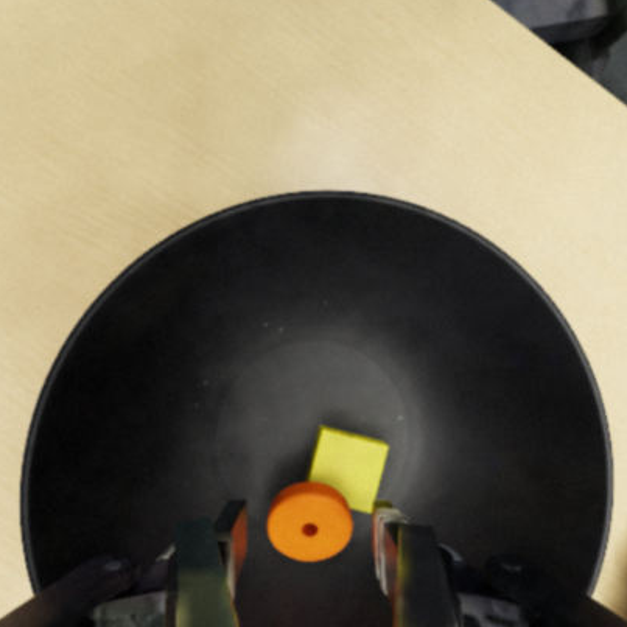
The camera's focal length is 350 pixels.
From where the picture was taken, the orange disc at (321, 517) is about 0.13 metres away.
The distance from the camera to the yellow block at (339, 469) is 0.15 metres.
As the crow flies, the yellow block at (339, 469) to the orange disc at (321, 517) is 0.02 metres.
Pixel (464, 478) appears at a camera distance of 0.15 metres.
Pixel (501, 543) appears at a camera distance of 0.13 metres.
